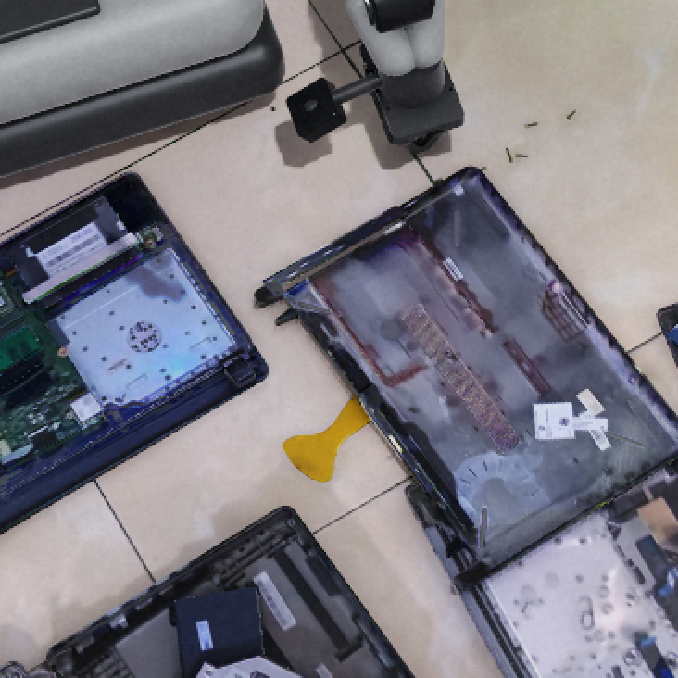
### Estimate how far from the lens point (512,247) is. Give it in meters. Just the number.
2.44

### Estimate how far from the lens the dark grey laptop cover seen at (502,341) is. Give it in meters. Just the number.
2.40

### Estimate how far from the lens point (371,640) is. Give it in meters. Just the number.
2.27

